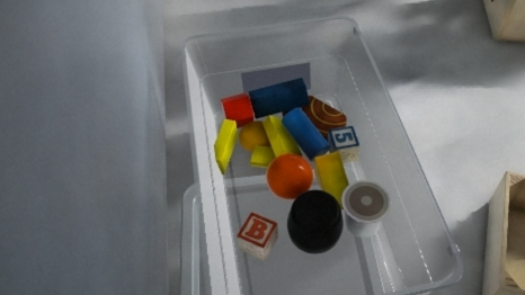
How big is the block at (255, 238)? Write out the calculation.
True size ≈ 4.0 cm
Edge pixels: (248, 253), (266, 218)
Apparent size = √((266 − 248)² + (253 − 218)²) = 39 px
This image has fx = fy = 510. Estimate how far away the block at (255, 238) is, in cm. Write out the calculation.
Depth = focal length × true size / apparent size = 510 × 4.0 / 39 = 52.3 cm
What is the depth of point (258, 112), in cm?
61.3
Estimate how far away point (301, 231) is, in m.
0.490
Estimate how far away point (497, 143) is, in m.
0.635
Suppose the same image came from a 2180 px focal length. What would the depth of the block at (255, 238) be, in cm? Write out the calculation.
Depth = focal length × true size / apparent size = 2180 × 4.0 / 39 = 223.6 cm
